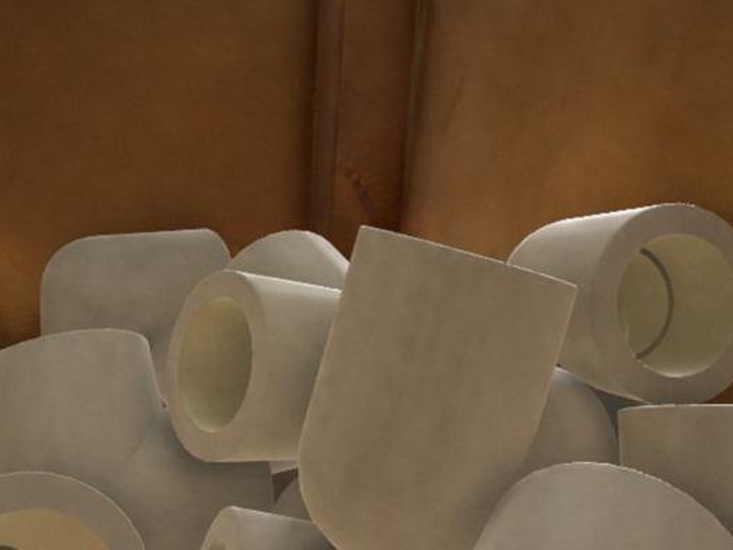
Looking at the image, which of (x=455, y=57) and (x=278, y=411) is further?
(x=455, y=57)

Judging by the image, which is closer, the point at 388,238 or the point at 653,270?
the point at 388,238

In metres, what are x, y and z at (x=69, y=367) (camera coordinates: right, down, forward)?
(-0.053, 0.017, 0.134)

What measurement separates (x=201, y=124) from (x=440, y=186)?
82 millimetres

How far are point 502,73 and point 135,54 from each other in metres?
0.115

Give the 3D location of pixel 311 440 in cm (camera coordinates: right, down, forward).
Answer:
(-0.8, 2.3, 10.2)

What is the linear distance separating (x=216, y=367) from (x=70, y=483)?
4.3cm

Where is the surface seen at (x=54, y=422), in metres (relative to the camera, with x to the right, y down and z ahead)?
(-0.054, 0.026, 0.130)

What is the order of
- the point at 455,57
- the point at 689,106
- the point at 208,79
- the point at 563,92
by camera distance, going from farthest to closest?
1. the point at 208,79
2. the point at 455,57
3. the point at 563,92
4. the point at 689,106

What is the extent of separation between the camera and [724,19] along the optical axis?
0.432 ft

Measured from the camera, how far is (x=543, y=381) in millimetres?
100

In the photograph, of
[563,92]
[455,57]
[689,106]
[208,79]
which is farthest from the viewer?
[208,79]

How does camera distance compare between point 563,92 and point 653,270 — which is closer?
point 653,270

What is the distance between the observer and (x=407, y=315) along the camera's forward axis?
0.308ft

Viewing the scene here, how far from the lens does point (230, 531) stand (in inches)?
4.25

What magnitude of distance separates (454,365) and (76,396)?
75mm

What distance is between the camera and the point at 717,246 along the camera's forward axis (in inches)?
4.69

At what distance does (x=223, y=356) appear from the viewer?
0.143m

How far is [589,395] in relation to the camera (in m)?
0.119

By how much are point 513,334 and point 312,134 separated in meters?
0.179

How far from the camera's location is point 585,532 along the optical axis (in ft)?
0.252

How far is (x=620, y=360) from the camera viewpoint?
11.4 cm

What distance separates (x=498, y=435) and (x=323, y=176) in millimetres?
166
